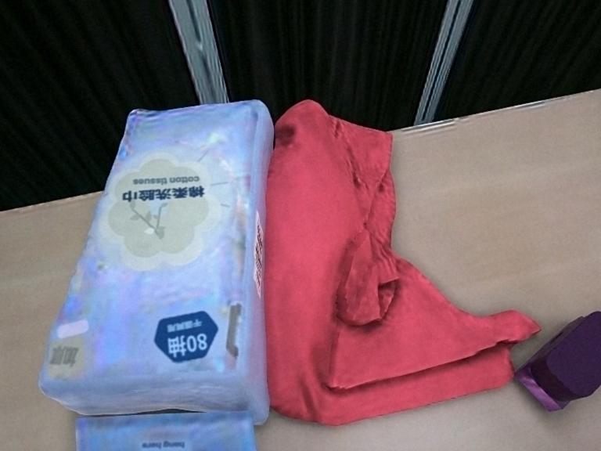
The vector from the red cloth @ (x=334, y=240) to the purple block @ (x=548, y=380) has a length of 158 mm.
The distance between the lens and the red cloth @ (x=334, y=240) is 267 mm.
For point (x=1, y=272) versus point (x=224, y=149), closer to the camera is point (x=224, y=149).
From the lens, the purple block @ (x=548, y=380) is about 235 mm away.
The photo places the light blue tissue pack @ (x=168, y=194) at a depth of 254 mm.
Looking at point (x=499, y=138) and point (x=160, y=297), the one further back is point (x=499, y=138).
